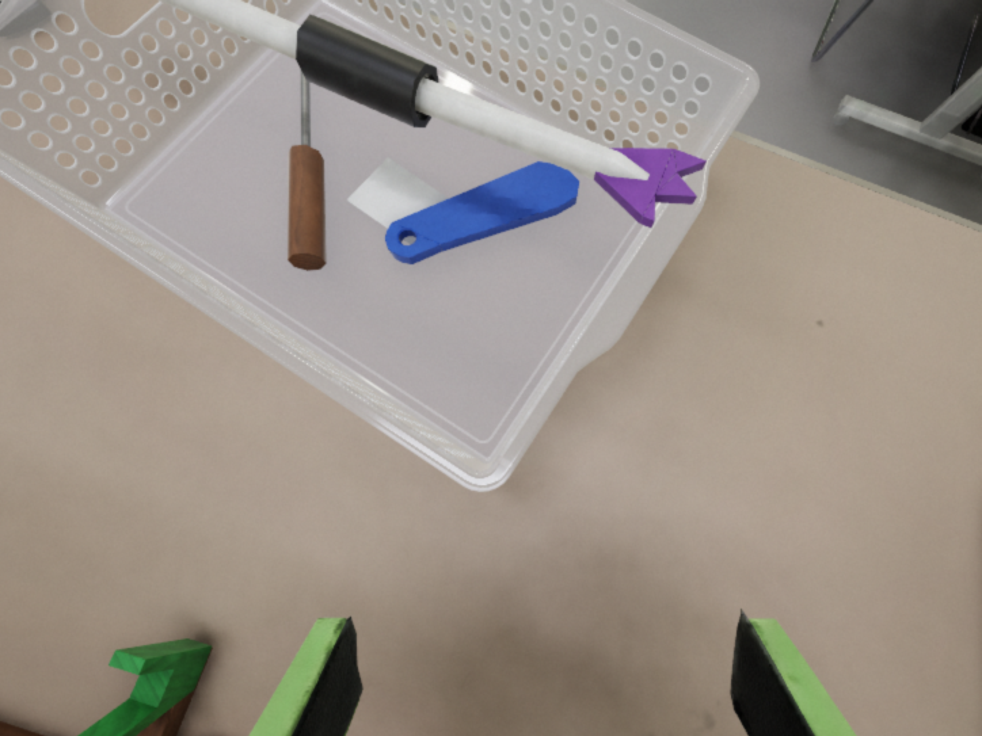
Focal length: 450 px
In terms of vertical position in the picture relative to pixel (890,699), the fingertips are further up.
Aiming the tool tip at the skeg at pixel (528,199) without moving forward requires 0.004 m left and 0.114 m up.
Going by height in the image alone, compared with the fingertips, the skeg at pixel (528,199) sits higher.
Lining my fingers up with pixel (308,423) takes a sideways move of 0.115 m left.
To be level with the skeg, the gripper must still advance 0.177 m.
